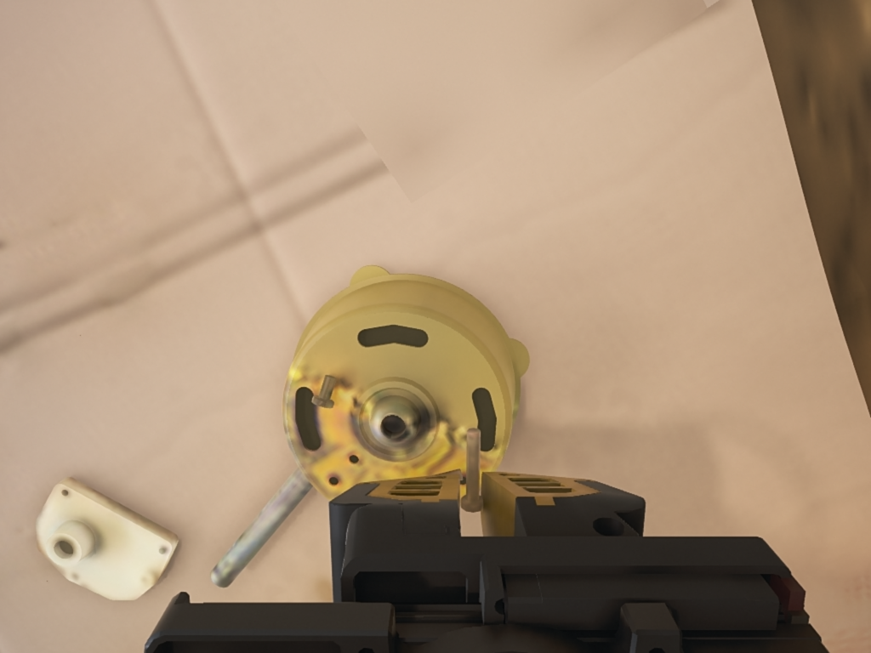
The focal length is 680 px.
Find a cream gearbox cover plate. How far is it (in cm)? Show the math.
Pixel: (82, 536)
Opposite edges: (40, 512), (159, 577)
Size in pixels = sqrt((159 - 40)**2 + (577 - 512)**2) = 136 px
True size ~ 5.2 cm
Distance from the camera = focal length * true size / size in pixels = 680 * 5.2 / 136 = 26.0 cm
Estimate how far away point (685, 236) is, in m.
0.23
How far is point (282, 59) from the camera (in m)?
0.23
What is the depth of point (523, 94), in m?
0.22
